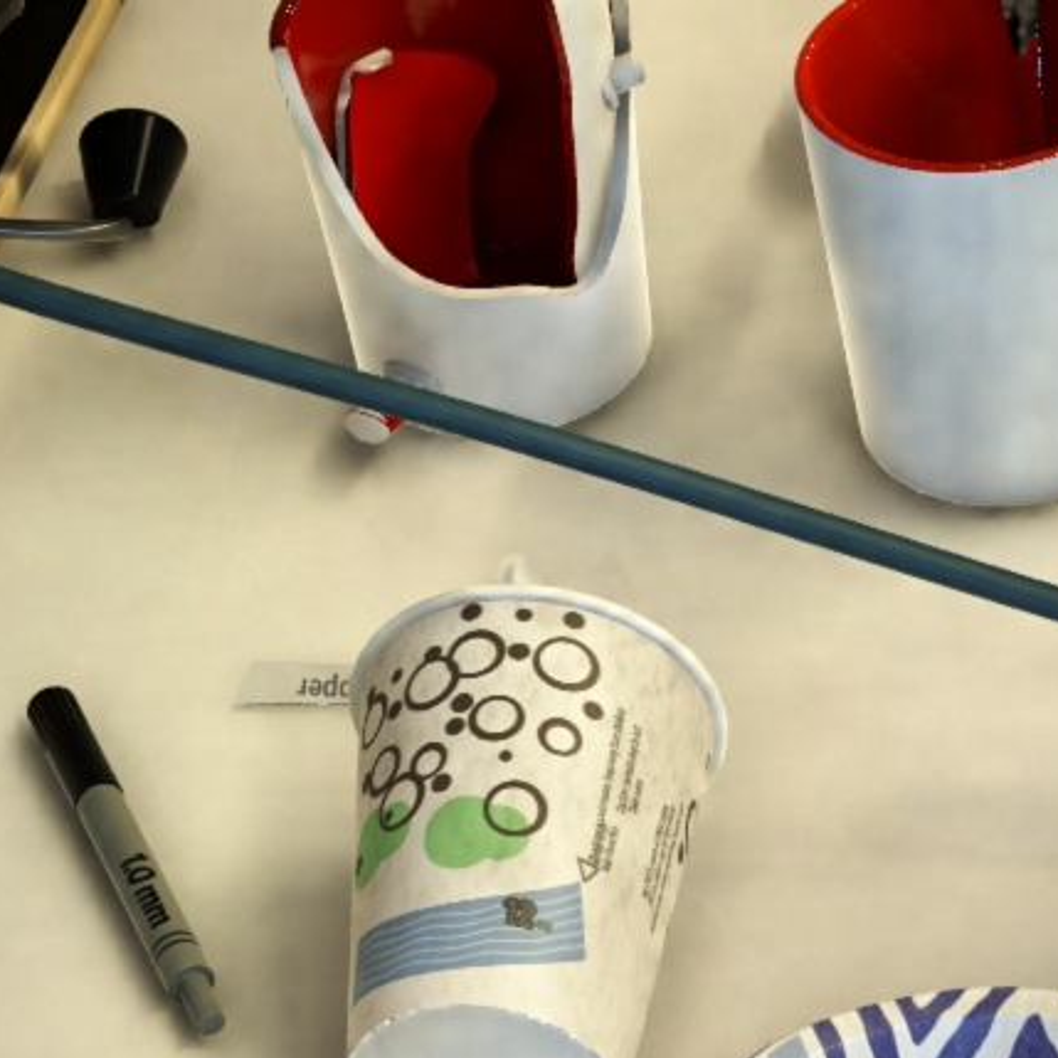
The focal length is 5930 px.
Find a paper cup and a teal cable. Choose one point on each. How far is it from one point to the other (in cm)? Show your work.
Paper cup: at (529, 901), depth ~ 129.9 cm
Teal cable: at (408, 403), depth ~ 134.9 cm
Gap in the image plane ~ 11.5 cm
Depth gap = 134.9 - 129.9 = 5.0 cm
Distance = sqrt(gap in the image plane**2 + depth gap**2) = sqrt(11.5**2 + 5.0**2) = 12.5 cm
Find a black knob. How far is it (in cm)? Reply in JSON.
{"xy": [112, 154], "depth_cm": 161.2}
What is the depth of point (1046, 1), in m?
1.477
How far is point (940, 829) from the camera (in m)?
1.399
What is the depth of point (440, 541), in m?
1.502
